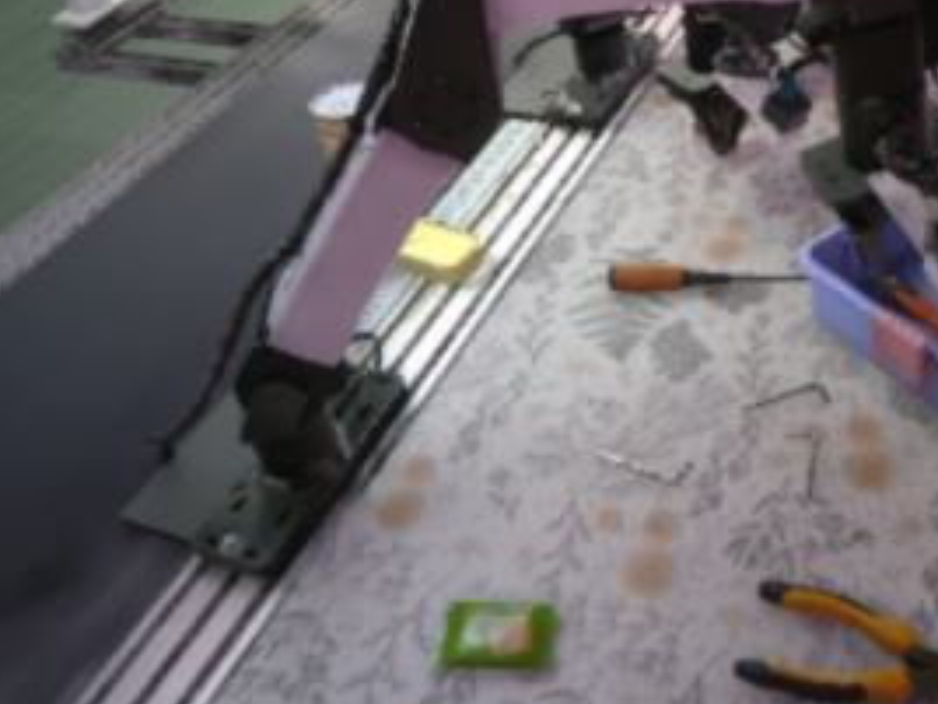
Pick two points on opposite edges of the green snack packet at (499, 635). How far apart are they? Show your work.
Real size ~ 7.6 cm
Edges: (441, 633), (552, 638)
Size in the image = sqrt((552 - 441)**2 + (638 - 633)**2) = 111 px
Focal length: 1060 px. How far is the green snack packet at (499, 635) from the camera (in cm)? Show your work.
Depth = focal length * real size / size in the image = 1060 * 7.6 / 111 = 72.6 cm
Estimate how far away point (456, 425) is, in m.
0.868
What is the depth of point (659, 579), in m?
0.733
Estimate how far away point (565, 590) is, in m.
0.735
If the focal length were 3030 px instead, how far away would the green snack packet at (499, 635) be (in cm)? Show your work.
Depth = focal length * real size / size in the image = 3030 * 7.6 / 111 = 207.5 cm
